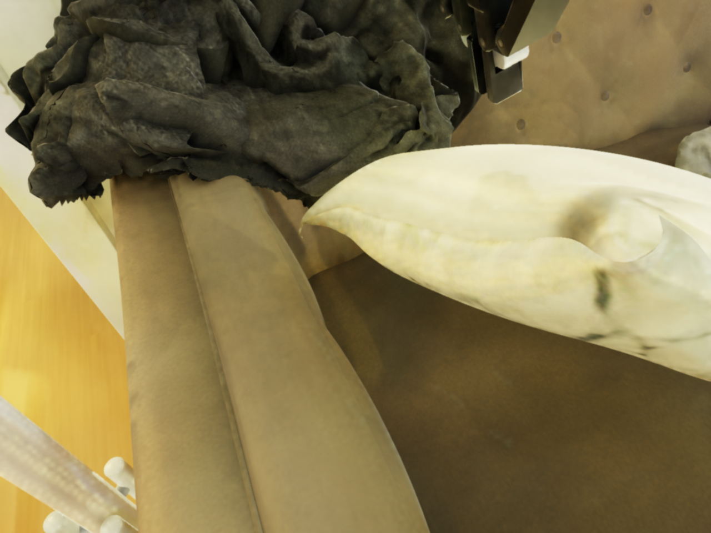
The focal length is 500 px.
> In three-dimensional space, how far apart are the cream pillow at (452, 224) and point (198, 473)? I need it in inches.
8.7 inches.
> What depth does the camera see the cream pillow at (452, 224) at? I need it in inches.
12.2 inches.
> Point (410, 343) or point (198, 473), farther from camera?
Point (410, 343).
